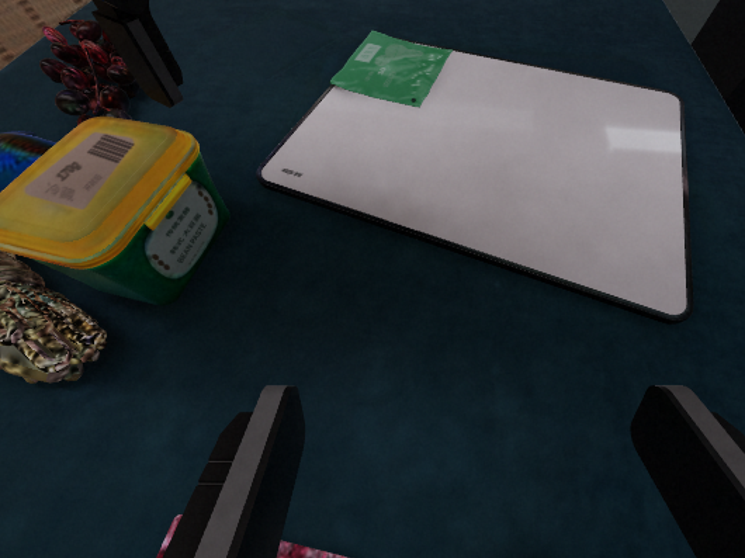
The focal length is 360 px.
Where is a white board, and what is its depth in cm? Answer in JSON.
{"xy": [598, 151], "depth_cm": 27.3}
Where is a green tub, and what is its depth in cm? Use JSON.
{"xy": [153, 269], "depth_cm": 18.7}
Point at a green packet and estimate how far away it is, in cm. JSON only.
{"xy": [370, 72], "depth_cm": 32.6}
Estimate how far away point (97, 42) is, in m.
0.337
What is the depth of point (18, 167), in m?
0.245
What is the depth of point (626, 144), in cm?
27.7
